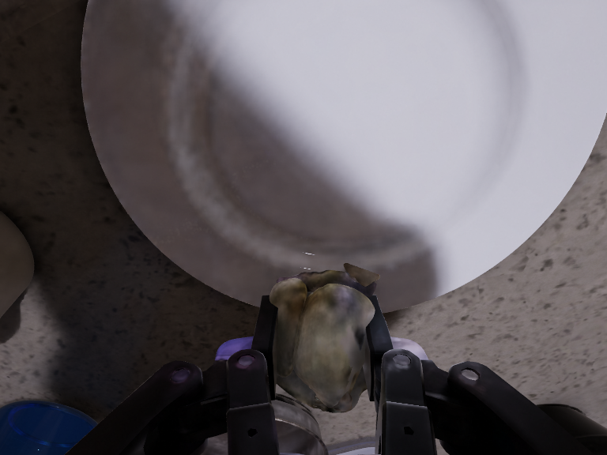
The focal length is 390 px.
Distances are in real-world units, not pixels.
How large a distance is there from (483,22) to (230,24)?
102 millimetres

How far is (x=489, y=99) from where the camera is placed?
177 millimetres

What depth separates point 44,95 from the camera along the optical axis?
7.13 inches

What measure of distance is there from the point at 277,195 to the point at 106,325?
16.2cm

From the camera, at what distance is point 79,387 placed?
0.313 metres

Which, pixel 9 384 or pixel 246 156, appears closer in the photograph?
pixel 246 156

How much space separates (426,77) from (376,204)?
0.068m

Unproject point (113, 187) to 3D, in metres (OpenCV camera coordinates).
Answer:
(-0.090, -0.019, 0.185)

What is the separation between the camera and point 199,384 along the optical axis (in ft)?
0.370

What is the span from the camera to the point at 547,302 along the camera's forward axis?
26.1 centimetres

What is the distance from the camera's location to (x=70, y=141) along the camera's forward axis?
194 millimetres

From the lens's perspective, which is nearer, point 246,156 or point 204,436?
point 204,436

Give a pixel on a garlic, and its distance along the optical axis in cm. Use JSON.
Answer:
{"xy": [318, 343], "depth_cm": 13.4}

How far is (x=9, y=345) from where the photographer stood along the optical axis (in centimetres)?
28.3

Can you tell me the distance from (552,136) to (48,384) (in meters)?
0.379

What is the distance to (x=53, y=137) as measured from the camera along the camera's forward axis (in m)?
0.193

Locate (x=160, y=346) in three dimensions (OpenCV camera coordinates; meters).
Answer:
(-0.104, 0.086, 0.284)

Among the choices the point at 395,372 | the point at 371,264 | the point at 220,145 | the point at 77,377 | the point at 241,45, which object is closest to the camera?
the point at 395,372
